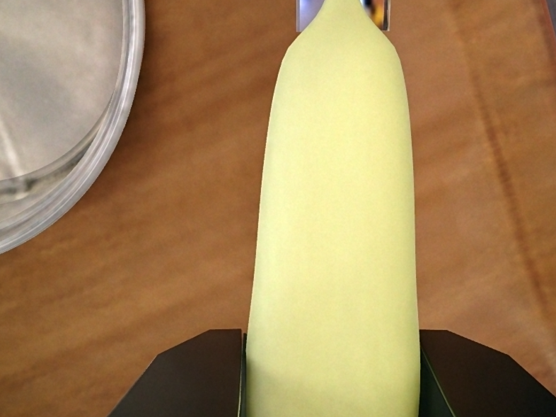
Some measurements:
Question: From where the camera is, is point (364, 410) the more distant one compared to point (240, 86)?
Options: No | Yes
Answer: No

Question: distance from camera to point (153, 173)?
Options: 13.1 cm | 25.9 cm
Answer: 13.1 cm

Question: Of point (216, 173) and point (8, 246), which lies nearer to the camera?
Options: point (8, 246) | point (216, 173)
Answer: point (8, 246)

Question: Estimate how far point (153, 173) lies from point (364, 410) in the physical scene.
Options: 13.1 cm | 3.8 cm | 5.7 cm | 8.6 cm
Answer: 8.6 cm

